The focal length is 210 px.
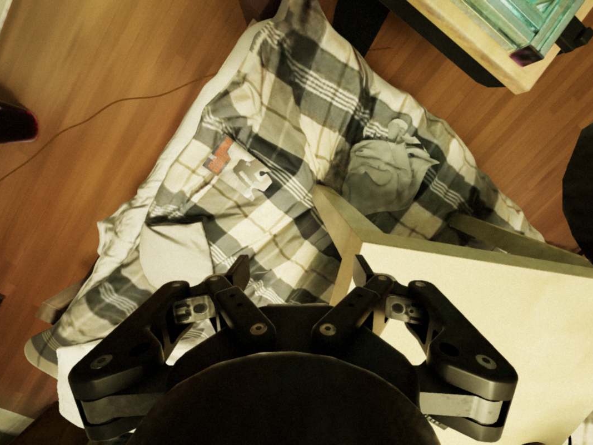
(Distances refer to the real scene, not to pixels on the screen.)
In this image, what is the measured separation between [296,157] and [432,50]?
3.763 feet

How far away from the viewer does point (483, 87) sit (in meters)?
1.15

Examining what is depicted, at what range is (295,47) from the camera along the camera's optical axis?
53.3 cm

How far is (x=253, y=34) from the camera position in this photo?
0.57 m

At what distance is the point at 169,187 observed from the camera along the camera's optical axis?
24.61 inches

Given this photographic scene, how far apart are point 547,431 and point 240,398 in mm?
722

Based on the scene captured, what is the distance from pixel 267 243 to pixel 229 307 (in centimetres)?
57.6

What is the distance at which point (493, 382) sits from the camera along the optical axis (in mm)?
60

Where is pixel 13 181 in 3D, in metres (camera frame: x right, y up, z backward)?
(-1.532, 0.226, -1.260)

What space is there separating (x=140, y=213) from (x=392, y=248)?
0.70m

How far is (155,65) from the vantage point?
1.11m

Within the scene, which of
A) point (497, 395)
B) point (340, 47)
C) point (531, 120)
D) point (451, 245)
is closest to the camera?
point (497, 395)

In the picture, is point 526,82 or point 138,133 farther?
point 138,133

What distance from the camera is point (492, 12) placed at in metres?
0.33

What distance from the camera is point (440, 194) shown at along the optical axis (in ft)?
2.13

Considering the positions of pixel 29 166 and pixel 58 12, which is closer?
pixel 58 12

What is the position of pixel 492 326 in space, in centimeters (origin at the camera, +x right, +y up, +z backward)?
(28.5, -15.1, -29.2)
